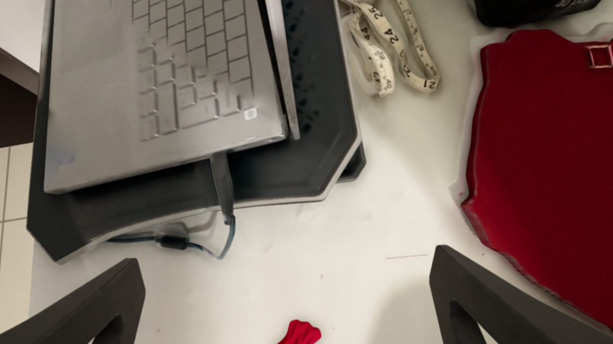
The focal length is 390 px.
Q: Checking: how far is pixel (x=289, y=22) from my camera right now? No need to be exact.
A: 0.30 meters
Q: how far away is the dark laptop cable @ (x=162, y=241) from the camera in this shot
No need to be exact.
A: 0.34 meters
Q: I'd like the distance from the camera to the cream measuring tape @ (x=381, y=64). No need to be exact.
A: 0.34 meters
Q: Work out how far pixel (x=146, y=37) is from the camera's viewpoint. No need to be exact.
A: 0.33 meters
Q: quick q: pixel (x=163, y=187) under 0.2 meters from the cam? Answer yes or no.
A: no
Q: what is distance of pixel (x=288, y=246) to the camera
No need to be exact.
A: 0.34 meters
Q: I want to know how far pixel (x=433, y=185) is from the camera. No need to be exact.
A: 0.34 meters
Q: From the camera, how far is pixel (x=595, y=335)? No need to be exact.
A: 0.06 meters
